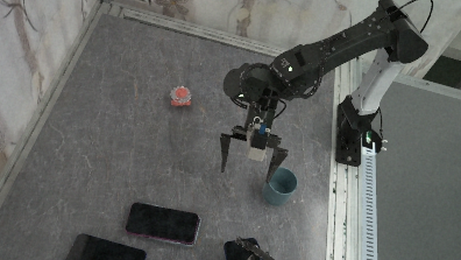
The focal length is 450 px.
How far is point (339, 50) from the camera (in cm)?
86.4
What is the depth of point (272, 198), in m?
1.04
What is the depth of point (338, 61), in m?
0.89
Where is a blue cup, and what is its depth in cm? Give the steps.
Pixel: (289, 182)
Edge pixels: (267, 202), (292, 172)
Apparent size = √((292 − 267)² + (202 − 172)²) = 39 px
Actual size ≈ 9.4 cm
Distance = focal length × actual size / apparent size = 450 × 9.4 / 39 = 108.5 cm
